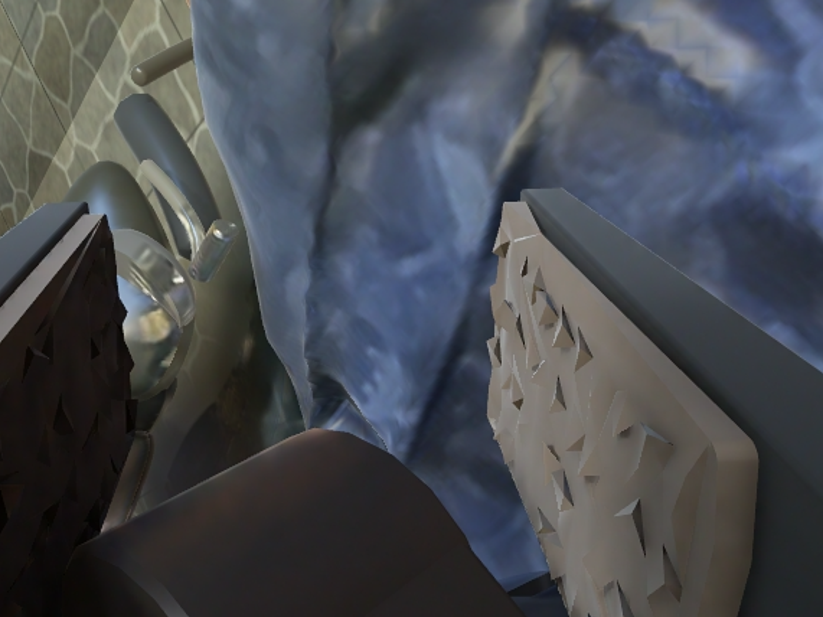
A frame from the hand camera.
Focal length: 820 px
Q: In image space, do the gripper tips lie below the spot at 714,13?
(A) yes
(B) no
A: A
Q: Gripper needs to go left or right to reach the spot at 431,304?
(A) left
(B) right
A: B
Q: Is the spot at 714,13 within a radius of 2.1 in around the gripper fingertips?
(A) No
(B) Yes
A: A
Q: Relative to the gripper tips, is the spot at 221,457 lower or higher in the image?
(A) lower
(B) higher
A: A
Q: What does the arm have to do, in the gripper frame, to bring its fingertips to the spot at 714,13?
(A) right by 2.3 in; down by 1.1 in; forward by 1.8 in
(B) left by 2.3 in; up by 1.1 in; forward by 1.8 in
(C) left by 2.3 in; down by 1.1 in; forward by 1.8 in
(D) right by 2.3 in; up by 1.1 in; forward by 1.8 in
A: D
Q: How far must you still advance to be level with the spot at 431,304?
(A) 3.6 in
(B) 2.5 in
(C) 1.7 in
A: B
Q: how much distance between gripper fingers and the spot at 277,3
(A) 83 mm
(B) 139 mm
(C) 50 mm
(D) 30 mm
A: A
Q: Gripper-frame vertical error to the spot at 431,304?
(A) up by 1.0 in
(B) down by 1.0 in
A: B
